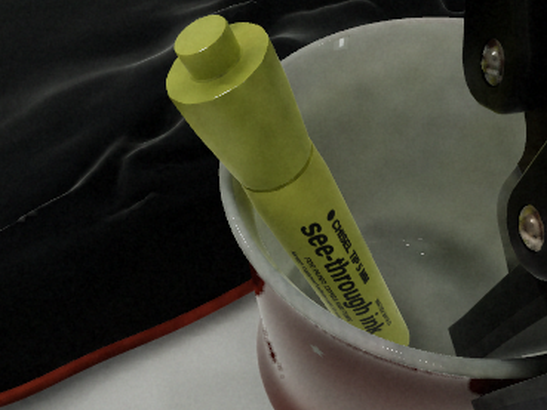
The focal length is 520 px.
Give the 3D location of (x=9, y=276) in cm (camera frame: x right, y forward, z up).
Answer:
(-10.3, 20.5, -2.8)

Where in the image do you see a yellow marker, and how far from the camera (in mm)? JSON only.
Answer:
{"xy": [349, 287], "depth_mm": 124}

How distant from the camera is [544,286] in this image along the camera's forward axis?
0.061m

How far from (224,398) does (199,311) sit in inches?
1.51

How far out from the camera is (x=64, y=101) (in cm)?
28.6

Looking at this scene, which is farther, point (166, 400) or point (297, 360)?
point (166, 400)

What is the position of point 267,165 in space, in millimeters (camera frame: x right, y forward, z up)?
(-1, 90, 7)

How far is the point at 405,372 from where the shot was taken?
8.7 centimetres

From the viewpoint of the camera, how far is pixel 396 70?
13.7cm

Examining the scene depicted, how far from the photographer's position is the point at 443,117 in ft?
0.487

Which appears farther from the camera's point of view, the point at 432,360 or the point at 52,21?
the point at 52,21

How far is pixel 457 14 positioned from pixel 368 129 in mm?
175

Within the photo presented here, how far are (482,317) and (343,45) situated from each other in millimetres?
77

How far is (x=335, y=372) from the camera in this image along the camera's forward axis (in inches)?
3.95

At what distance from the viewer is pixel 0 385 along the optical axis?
204 mm

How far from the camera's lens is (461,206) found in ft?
0.557

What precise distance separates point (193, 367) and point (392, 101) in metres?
0.139

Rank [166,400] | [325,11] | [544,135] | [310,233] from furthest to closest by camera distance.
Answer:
[325,11] → [166,400] → [310,233] → [544,135]
